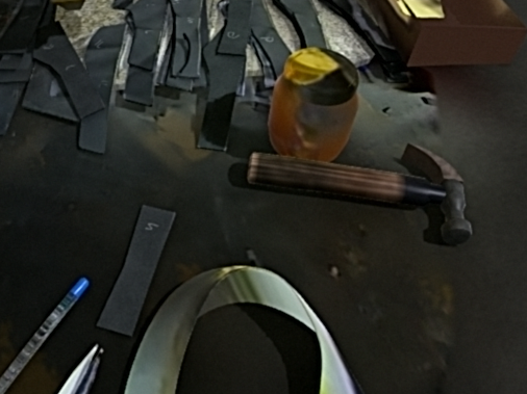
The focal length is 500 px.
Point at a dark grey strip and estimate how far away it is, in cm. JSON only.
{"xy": [135, 282], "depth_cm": 36.8}
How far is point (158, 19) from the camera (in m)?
0.517
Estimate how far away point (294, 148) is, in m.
0.431
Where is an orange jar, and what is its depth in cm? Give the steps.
Pixel: (298, 120)
Edge pixels: (269, 111), (350, 130)
Span in the image = √((350 - 269)² + (130 - 111)²) = 83 px
Physical span ≈ 7.2 cm
Distance from the camera = focal length · physical span / span in the image = 500 · 7.2 / 83 = 43.4 cm
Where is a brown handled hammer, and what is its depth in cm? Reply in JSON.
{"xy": [285, 175], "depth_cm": 42.2}
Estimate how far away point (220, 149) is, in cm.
44.8
